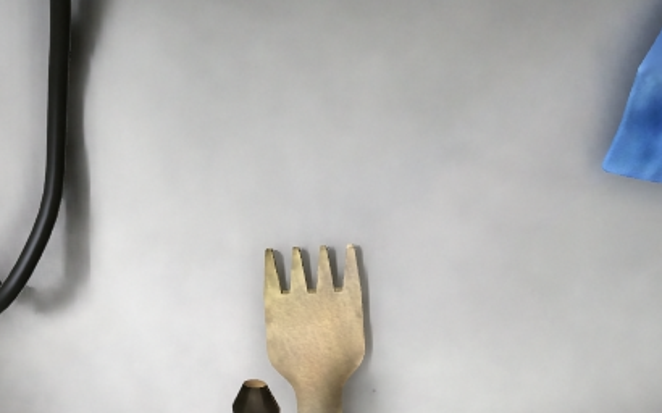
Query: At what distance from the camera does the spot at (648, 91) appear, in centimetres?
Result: Approximately 17.2cm.
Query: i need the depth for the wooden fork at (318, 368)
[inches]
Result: That's 8.2in.
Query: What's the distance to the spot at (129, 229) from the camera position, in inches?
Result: The depth is 7.5in.
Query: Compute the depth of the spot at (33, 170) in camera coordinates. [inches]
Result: It's roughly 7.2in from the lens.
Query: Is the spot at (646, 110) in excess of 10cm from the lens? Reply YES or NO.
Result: YES
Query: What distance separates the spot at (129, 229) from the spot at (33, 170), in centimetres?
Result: ~3.0cm
